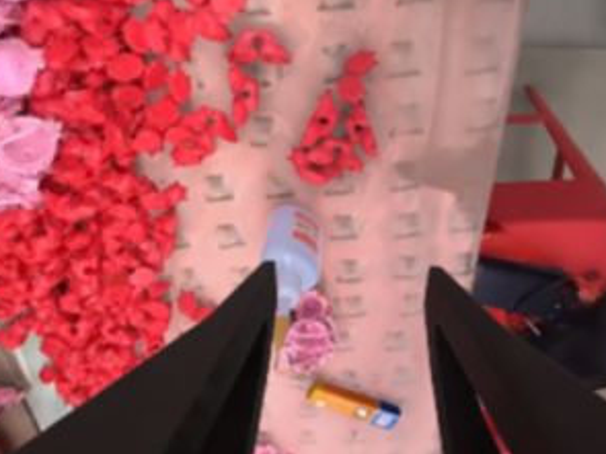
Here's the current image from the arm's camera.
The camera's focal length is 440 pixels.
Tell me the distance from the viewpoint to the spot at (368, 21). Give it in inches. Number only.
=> 8.2
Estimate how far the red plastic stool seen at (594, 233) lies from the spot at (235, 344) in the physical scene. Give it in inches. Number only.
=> 24.9
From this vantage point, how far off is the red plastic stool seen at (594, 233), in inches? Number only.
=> 22.2
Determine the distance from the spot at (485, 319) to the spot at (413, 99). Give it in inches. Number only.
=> 6.8
